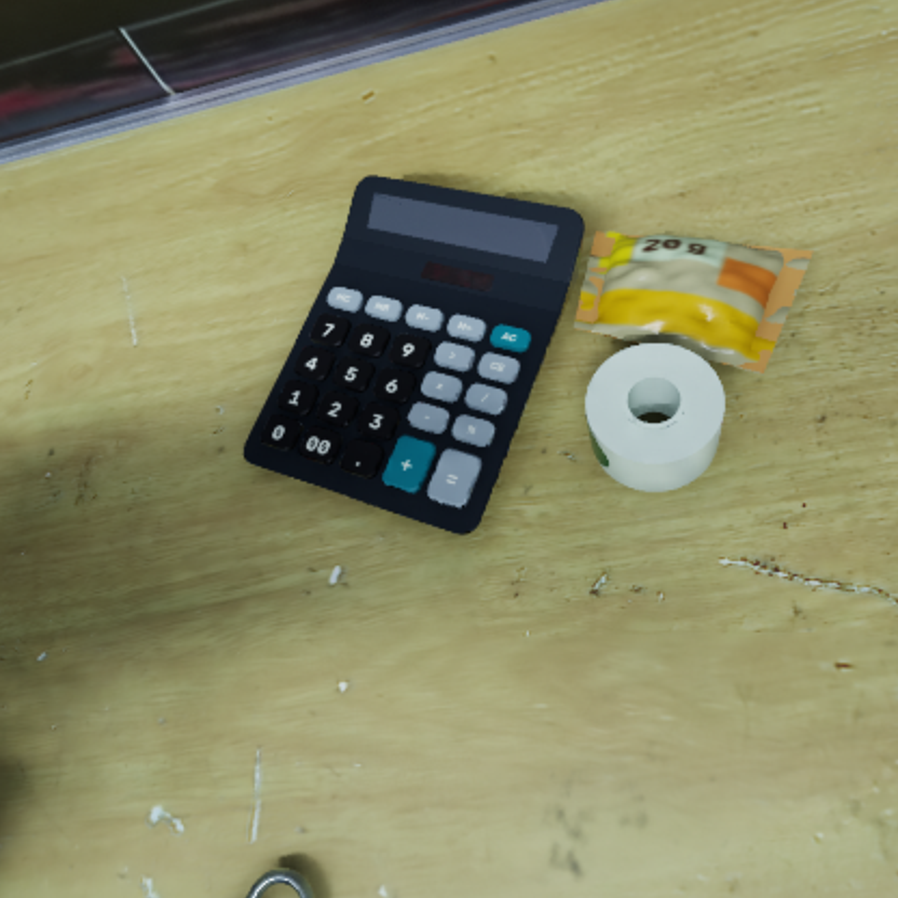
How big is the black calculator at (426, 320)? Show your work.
Actual size ≈ 15.2 cm
Edges: (356, 498), (478, 192)
Apparent size = sqrt((478 - 356)^2 + (498 - 192)^2) = 329 px
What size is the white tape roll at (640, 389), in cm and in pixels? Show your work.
Actual size ≈ 5.9 cm
Edges: (655, 343), (655, 492)
Apparent size = 492 - 343 = 149 px
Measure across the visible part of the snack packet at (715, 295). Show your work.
Actual size ≈ 9.1 cm
Edges: (587, 264), (787, 313)
Apparent size = sqrt((787 - 587)^2 + (313 - 264)^2) = 206 px
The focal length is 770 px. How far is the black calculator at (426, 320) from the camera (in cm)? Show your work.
Depth = focal length * actual size / apparent size = 770 * 15.2 / 329 = 35.6 cm
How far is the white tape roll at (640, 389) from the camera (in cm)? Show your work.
Depth = focal length * actual size / apparent size = 770 * 5.9 / 149 = 30.5 cm
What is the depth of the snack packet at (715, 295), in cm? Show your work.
Depth = focal length * actual size / apparent size = 770 * 9.1 / 206 = 34.0 cm
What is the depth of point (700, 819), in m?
0.258
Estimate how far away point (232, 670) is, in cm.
31.8
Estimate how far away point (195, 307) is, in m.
0.408
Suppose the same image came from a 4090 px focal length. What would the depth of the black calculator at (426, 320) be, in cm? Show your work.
Depth = focal length * actual size / apparent size = 4090 * 15.2 / 329 = 189.0 cm
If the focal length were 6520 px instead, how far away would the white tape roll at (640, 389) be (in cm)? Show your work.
Depth = focal length * actual size / apparent size = 6520 * 5.9 / 149 = 258.2 cm
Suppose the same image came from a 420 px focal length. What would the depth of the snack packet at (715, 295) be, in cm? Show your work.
Depth = focal length * actual size / apparent size = 420 * 9.1 / 206 = 18.6 cm
